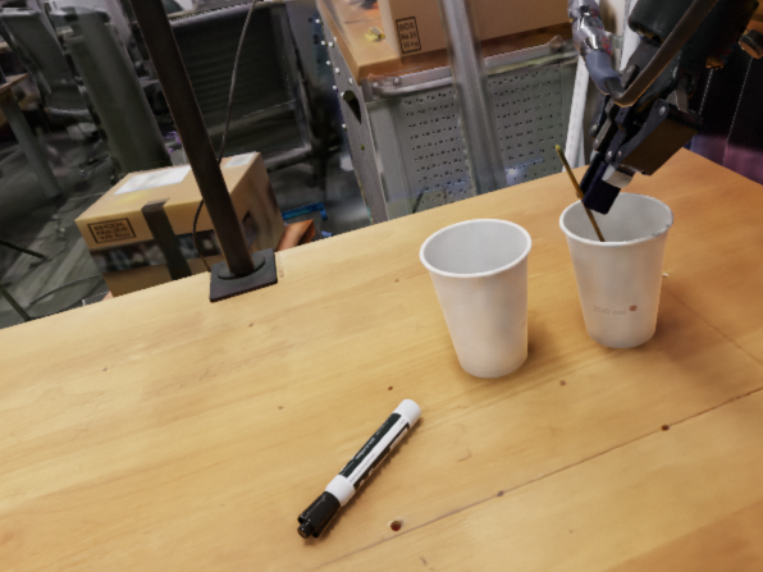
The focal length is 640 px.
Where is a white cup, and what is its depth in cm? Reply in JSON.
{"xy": [479, 296], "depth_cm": 47.8}
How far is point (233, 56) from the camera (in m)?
2.14
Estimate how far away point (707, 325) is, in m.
0.55
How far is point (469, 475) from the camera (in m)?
0.44
